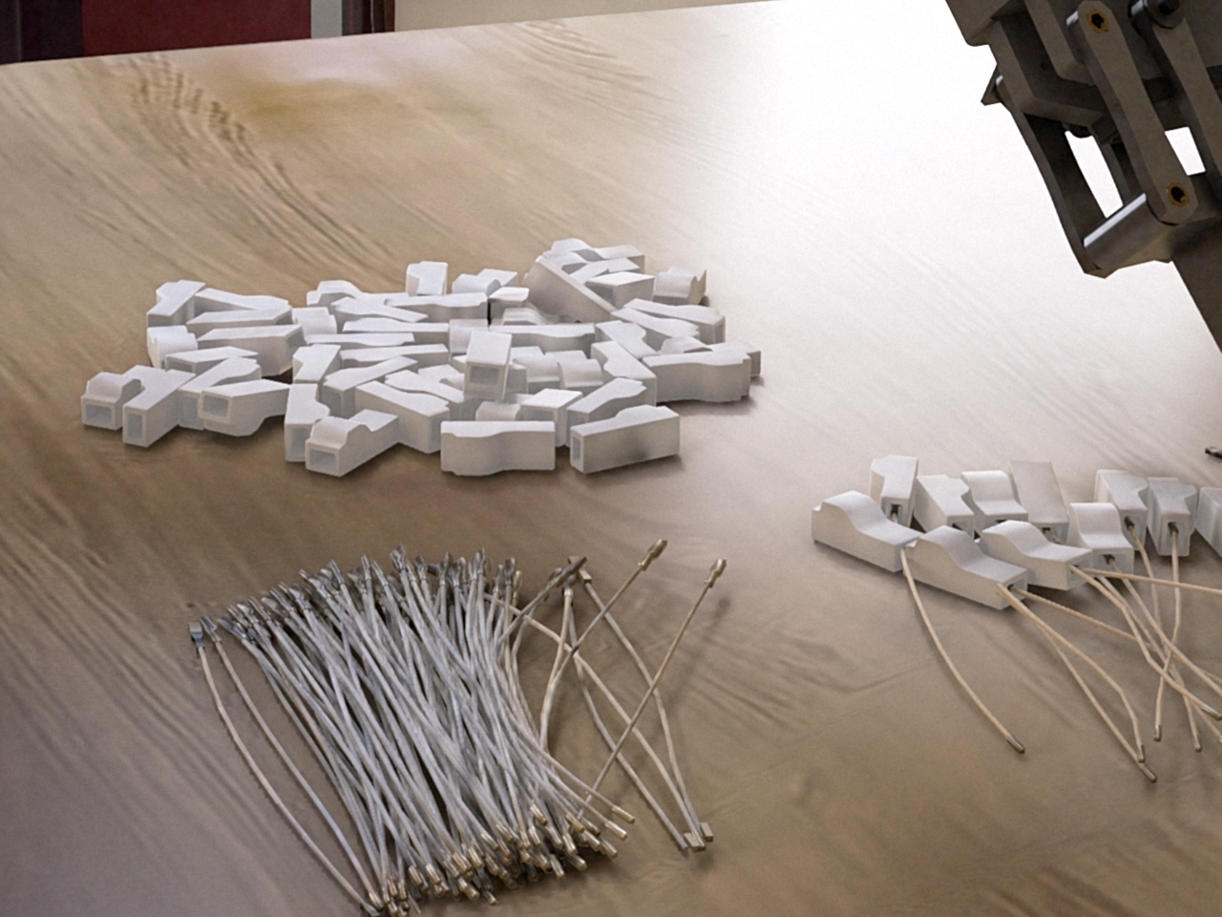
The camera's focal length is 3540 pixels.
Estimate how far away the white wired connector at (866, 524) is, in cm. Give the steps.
Actual span ≈ 1.4 cm
Edge pixels: (853, 555), (876, 502)
Span in pixels = √((876 − 853)² + (555 − 502)²) = 58 px
Depth = focal length × actual span ÷ span in pixels = 3540 × 1.4 ÷ 58 = 85.4 cm
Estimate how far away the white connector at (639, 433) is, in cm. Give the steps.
Actual span ≈ 2.7 cm
Edge pixels: (570, 448), (679, 425)
Span in pixels = √((679 − 570)² + (448 − 425)²) = 111 px
Depth = focal length × actual span ÷ span in pixels = 3540 × 2.7 ÷ 111 = 86.1 cm
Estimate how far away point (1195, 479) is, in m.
0.839
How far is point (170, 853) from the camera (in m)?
0.654
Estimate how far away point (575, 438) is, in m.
0.836
